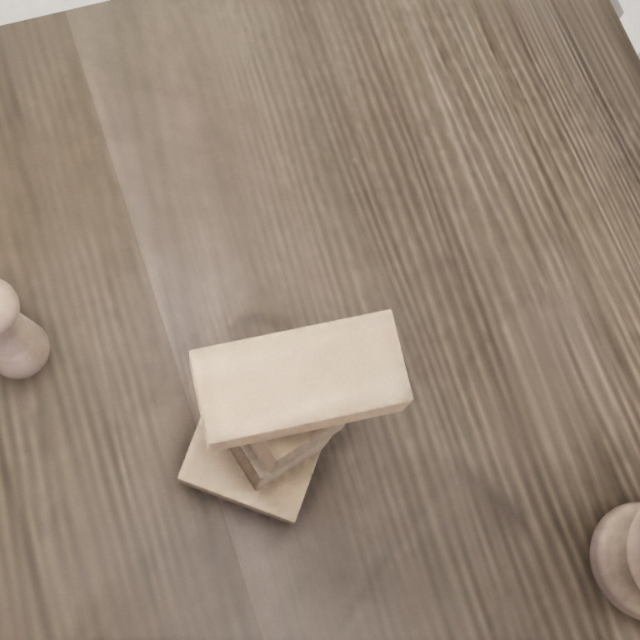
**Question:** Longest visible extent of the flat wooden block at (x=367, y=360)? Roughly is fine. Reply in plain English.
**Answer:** In the real world, the longest dimension of the flat wooden block at (x=367, y=360) is about 6 cm.

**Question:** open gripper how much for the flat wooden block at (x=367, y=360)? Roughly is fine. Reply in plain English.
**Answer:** The real-world width of the flat wooden block at (x=367, y=360) is close to 3 cm.

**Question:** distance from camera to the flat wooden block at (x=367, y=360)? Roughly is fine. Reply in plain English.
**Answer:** The flat wooden block at (x=367, y=360) has a depth from the camera of 25 cm.

